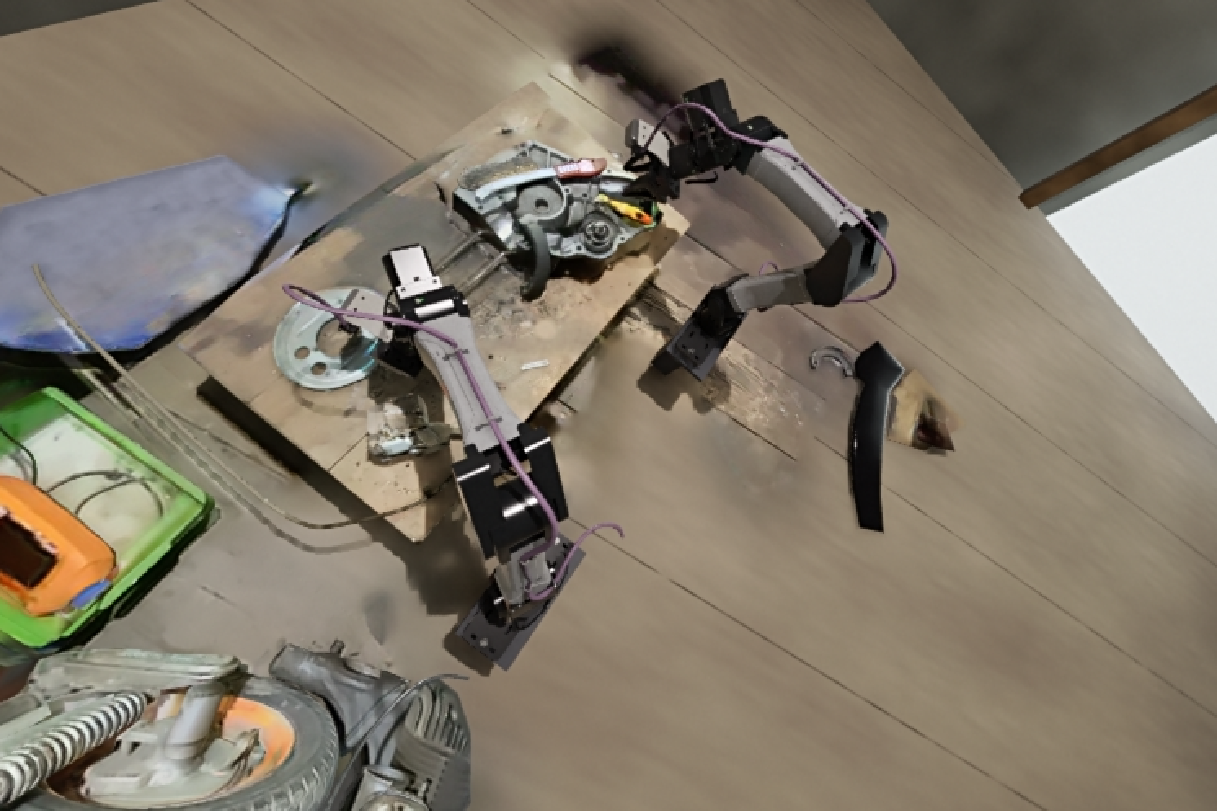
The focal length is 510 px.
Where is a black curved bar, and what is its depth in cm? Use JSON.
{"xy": [870, 407], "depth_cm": 150.5}
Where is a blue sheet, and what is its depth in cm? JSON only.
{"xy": [181, 255], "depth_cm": 96.8}
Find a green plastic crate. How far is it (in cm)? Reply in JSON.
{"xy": [175, 500], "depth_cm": 92.5}
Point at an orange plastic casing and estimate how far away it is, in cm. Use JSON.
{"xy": [28, 536], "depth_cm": 80.7}
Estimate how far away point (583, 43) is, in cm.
161.2
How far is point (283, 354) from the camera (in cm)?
82.3
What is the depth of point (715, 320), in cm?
101.6
